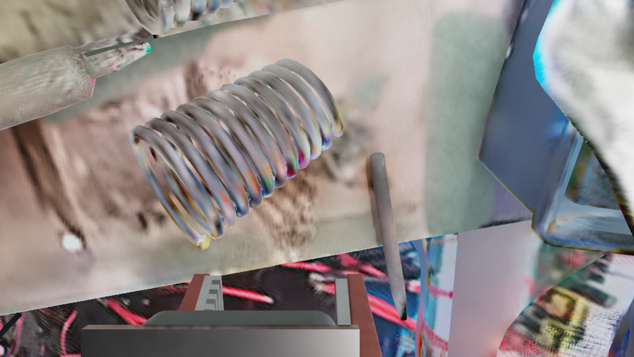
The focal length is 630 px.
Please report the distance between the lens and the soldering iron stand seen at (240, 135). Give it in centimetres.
About 17.9 cm.
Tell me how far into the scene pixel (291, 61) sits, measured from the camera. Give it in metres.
About 0.198 m.
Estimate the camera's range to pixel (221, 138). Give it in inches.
About 6.9 in.
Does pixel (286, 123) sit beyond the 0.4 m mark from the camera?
No.
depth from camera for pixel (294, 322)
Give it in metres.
About 0.072 m.
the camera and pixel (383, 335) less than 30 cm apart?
No.
